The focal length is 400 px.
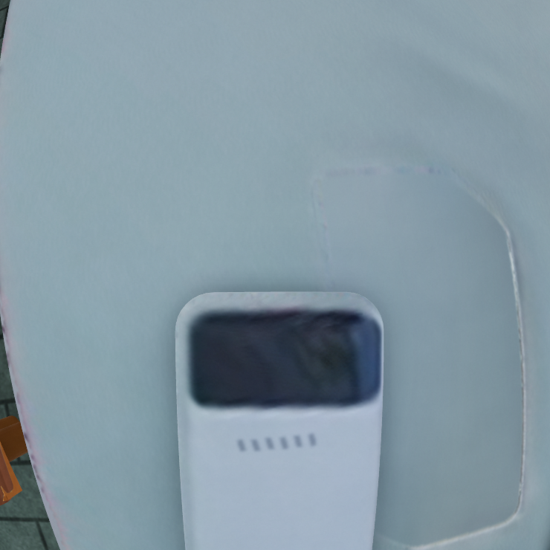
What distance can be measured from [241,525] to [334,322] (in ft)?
0.250

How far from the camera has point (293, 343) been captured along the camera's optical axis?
12.6 cm

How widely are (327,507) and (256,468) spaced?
0.094 feet

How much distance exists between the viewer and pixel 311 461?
121 millimetres

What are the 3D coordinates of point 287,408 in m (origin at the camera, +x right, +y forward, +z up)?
(0.004, 0.123, -0.042)

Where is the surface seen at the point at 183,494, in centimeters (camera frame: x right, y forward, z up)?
(-3.1, 11.8, -7.3)

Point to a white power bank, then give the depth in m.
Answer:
(306, 362), 0.125 m

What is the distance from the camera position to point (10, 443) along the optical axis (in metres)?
0.354

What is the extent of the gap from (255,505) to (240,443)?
23mm

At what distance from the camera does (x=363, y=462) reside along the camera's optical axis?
0.398 ft

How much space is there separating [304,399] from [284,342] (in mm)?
20

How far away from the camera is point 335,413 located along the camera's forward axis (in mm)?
123

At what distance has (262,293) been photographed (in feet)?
0.427

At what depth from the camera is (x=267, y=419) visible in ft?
0.401

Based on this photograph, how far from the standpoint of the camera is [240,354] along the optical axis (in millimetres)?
125
